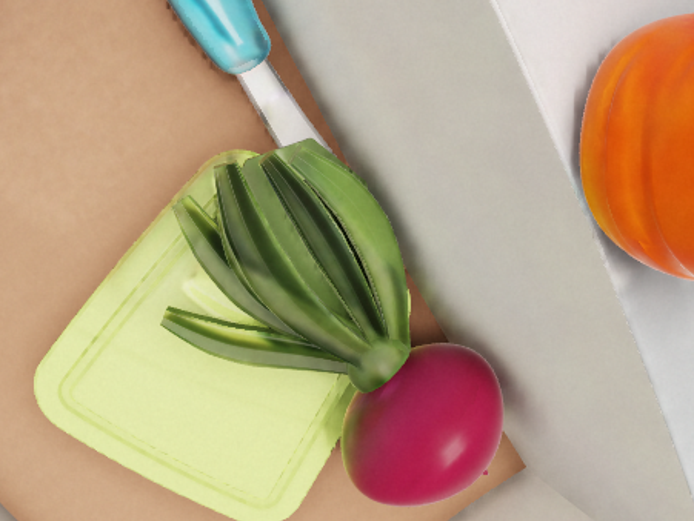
sensor-to-beet near (x=311, y=271) distance - 14.5 centimeters
sensor-to-orange carrot near (x=683, y=188) distance - 4.3 centimeters
sensor-to-point at (x=228, y=139) distance - 14.2 centimeters
sensor-to-point at (x=133, y=391) distance - 14.3 centimeters
